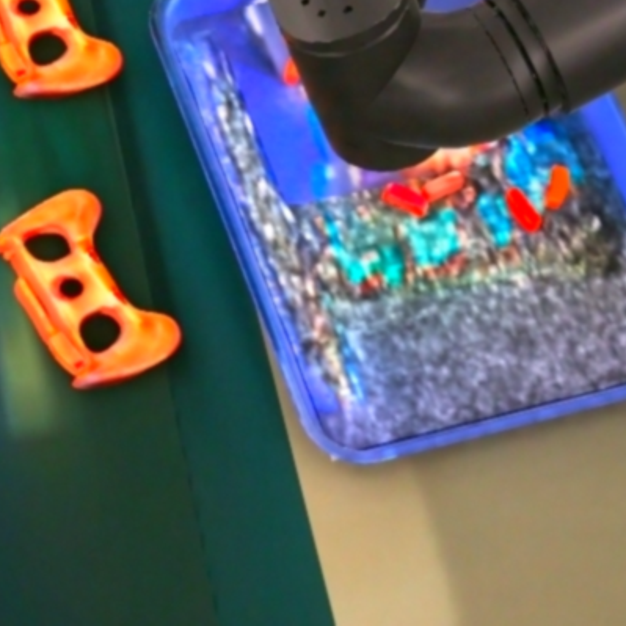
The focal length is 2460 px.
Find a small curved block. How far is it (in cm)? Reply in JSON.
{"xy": [419, 206], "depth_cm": 174.0}
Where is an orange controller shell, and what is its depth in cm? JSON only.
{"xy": [80, 66], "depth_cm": 176.7}
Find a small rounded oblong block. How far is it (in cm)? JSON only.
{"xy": [455, 181], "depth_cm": 175.4}
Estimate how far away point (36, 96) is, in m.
1.771
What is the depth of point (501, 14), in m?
1.361
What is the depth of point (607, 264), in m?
1.744
